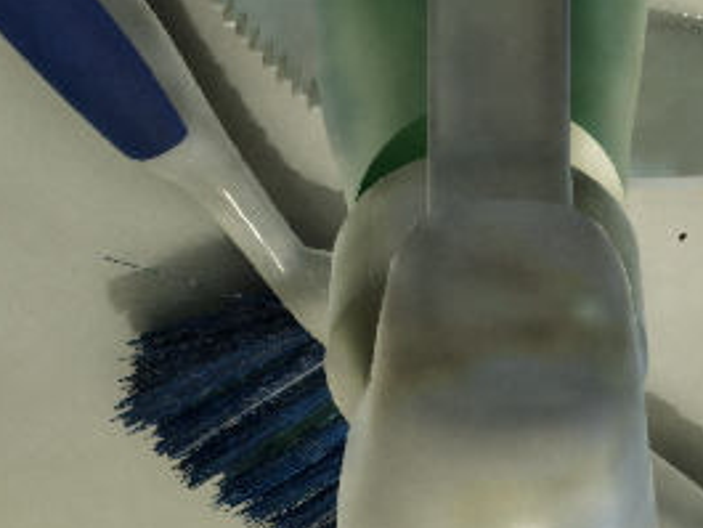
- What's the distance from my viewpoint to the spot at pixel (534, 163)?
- 0.163 meters
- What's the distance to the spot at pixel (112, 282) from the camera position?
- 0.488 meters
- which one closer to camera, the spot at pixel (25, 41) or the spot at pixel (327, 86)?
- the spot at pixel (327, 86)
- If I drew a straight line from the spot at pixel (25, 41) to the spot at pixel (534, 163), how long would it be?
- 0.262 meters
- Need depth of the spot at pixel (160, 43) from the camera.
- 0.418 meters
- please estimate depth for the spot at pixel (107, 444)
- 0.526 meters
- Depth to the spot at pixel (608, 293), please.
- 0.140 meters
